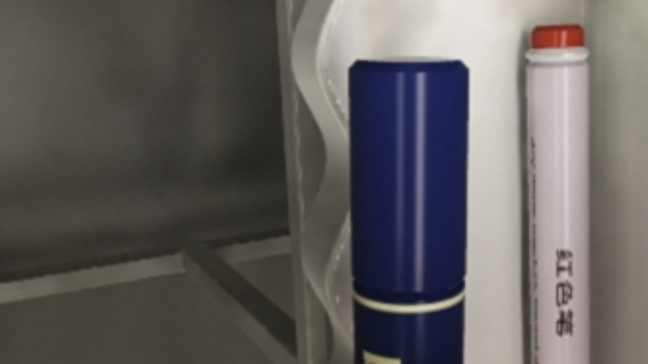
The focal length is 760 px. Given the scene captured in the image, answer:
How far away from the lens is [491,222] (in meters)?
0.195

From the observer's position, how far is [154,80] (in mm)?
742

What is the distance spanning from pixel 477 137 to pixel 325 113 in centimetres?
5.1

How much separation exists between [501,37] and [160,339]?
25.96 inches

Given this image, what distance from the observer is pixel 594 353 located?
20.8 cm

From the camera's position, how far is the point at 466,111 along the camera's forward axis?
0.098 meters

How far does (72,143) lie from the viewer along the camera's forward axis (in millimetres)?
724

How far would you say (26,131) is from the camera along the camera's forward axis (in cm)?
70.8

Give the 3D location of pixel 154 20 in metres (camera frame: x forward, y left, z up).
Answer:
(0.733, 0.154, 0.150)

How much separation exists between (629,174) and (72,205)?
0.624 metres

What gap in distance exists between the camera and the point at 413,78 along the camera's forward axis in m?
0.093

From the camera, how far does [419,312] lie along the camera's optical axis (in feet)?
0.327

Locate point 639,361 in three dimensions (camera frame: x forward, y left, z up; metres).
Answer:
(0.192, -0.083, -0.047)

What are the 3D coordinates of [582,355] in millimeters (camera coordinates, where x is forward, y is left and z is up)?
(192, -67, -45)

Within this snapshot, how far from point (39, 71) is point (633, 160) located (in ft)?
2.025

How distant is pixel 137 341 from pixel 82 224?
0.420 ft

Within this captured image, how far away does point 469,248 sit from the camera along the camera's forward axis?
0.639ft

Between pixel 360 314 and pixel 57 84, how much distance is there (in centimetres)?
66.0
